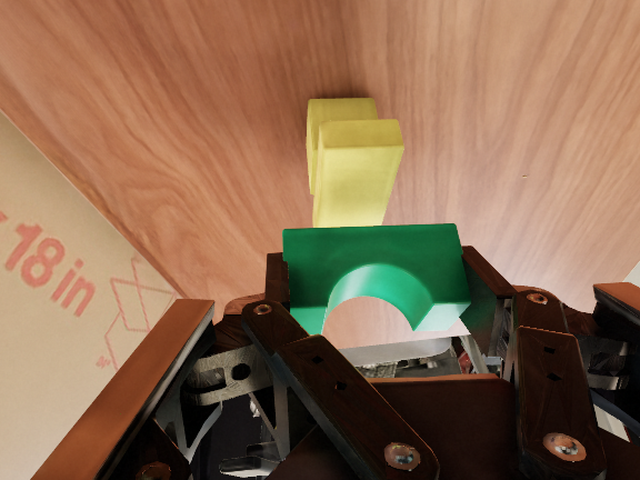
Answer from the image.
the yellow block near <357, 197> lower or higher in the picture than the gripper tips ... Higher.
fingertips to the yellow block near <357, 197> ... 1.2in.
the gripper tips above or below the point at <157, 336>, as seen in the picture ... Above.
